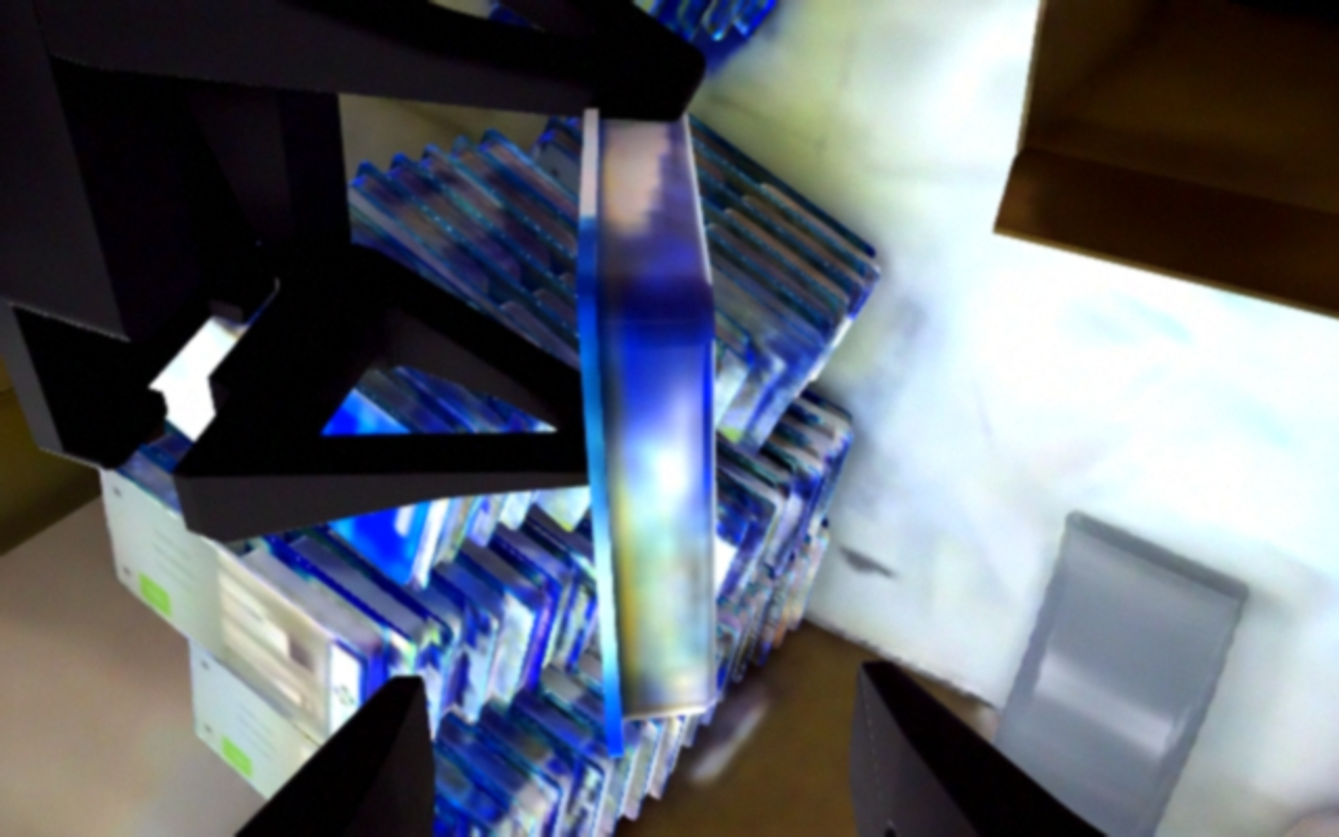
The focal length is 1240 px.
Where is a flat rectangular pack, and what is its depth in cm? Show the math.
Pixel: (632, 218)
Edges: (586, 434), (715, 426)
Apparent span = √((715 − 586)² + (434 − 426)²) = 129 px
Real span ≈ 1.4 cm
Distance from the camera = focal length × real span ÷ apparent span = 1240 × 1.4 ÷ 129 = 13.5 cm
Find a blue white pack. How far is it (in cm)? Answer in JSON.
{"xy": [486, 637], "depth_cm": 46.3}
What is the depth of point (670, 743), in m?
0.539
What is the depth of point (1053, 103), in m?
0.317
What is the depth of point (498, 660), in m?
0.486
